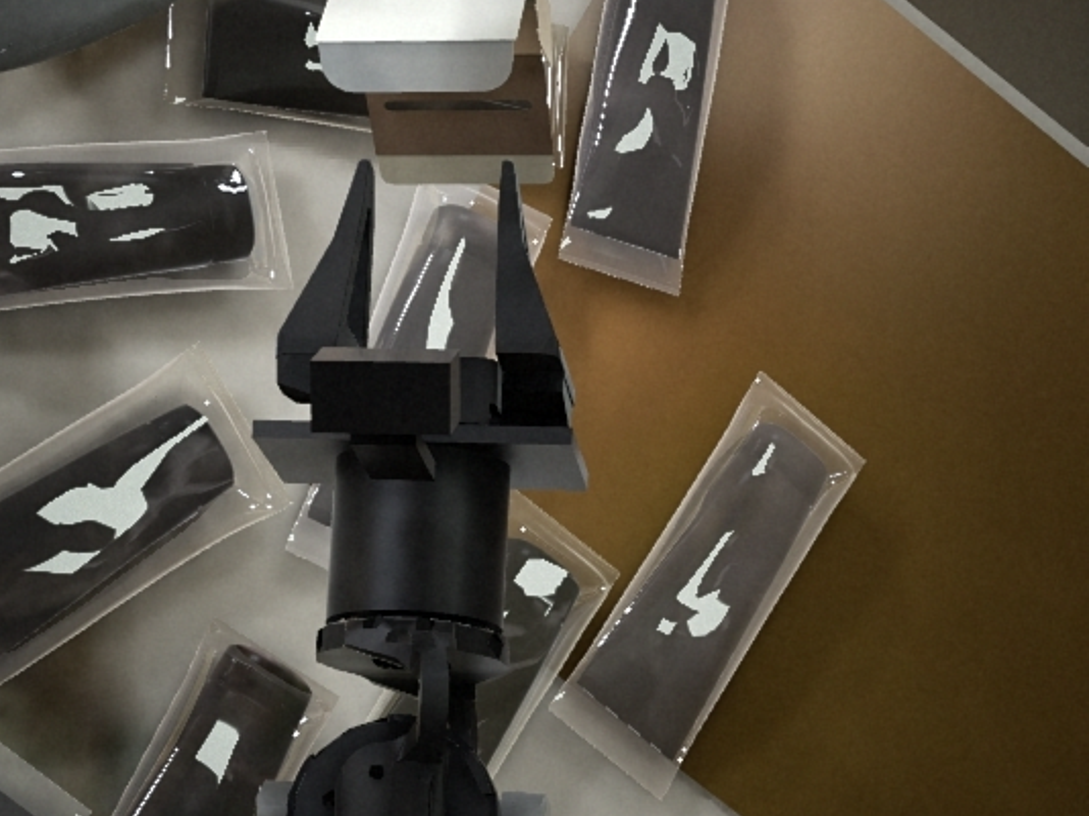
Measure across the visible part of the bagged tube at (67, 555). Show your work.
Actual size ≈ 6.5 cm
Endpoints: (11, 461), (103, 614)
Size in the image = √((103 - 11)² + (614 - 461)²) = 179 px
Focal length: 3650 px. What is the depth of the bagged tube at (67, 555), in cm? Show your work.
Depth = focal length · actual size / size in the image = 3650 · 6.5 / 179 = 132.5 cm
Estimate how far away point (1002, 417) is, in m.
1.528
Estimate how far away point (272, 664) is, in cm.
133.5
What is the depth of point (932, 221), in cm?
153.0
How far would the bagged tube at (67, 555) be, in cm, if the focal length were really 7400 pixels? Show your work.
Depth = focal length · actual size / size in the image = 7400 · 6.5 / 179 = 268.7 cm
